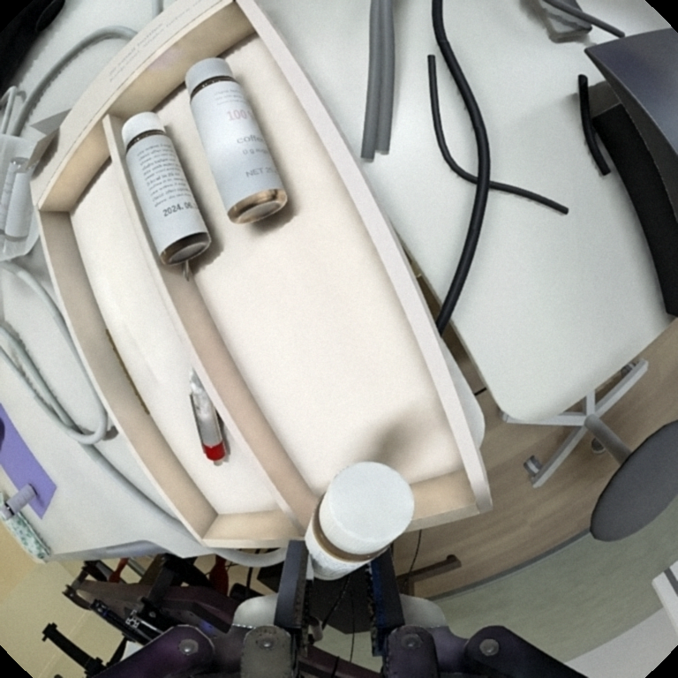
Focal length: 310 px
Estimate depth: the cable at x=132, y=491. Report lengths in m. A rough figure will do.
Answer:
0.21 meters
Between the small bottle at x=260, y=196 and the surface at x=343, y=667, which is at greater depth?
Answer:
the surface at x=343, y=667
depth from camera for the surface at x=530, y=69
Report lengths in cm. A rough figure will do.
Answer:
10 centimeters
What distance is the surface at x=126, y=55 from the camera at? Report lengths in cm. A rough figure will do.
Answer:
8 centimeters
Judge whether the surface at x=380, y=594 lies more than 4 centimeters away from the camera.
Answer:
yes
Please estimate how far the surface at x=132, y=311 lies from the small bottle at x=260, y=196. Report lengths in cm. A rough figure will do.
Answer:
11 centimeters
